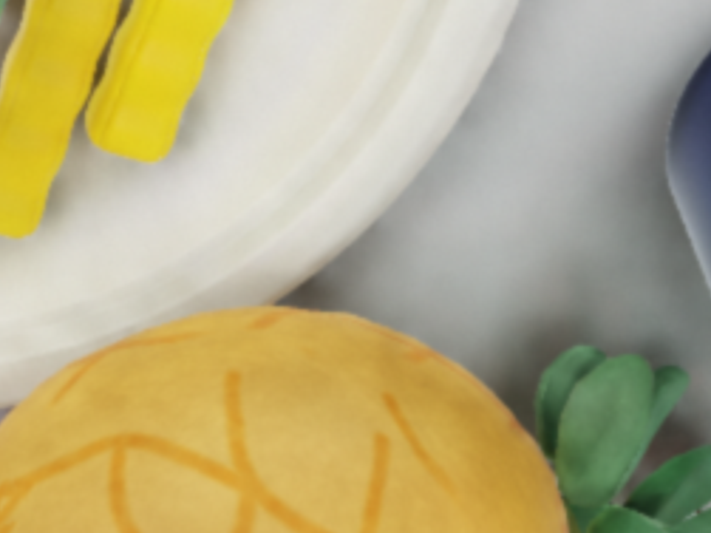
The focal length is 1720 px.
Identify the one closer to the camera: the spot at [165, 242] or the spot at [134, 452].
The spot at [134, 452].

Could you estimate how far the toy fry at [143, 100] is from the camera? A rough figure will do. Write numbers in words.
Twenty-six centimetres.

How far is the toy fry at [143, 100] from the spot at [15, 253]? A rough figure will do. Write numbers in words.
Four centimetres.

